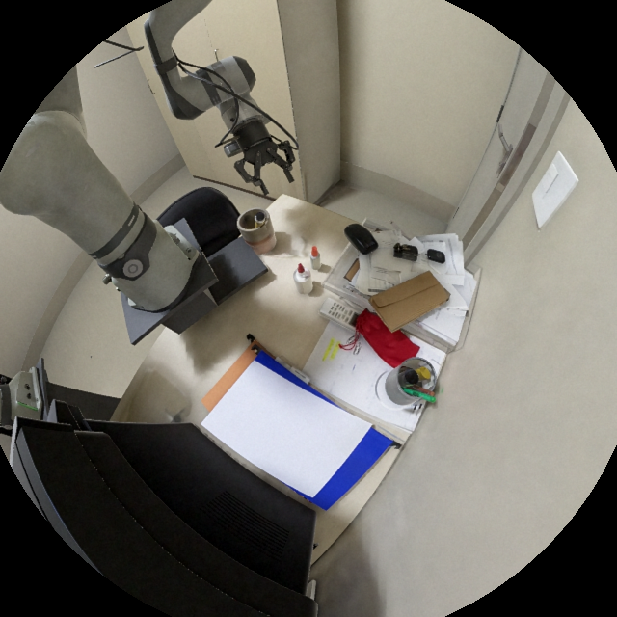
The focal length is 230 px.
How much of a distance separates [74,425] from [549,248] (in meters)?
0.729

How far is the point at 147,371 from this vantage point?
0.541 m

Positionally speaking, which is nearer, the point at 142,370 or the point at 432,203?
the point at 142,370

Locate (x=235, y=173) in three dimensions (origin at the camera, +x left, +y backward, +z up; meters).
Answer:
(0.634, -1.718, 1.179)

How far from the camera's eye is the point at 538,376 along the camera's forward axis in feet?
0.541

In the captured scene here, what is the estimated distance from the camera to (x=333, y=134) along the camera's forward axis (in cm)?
137.9

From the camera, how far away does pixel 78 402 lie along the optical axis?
484mm

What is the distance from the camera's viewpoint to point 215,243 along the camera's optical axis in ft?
2.166

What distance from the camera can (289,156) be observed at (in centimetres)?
46.1

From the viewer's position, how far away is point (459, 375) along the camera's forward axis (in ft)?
1.279

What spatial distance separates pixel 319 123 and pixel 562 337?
164.0cm

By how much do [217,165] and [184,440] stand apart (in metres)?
2.175

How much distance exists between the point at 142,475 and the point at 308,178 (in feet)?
5.660

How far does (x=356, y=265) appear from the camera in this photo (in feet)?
1.887

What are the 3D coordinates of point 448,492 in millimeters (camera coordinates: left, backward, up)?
(-185, -198, -242)

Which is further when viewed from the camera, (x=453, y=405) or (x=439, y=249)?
(x=439, y=249)

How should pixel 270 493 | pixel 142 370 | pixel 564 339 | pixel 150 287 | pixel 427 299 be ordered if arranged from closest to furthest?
pixel 564 339, pixel 150 287, pixel 270 493, pixel 427 299, pixel 142 370
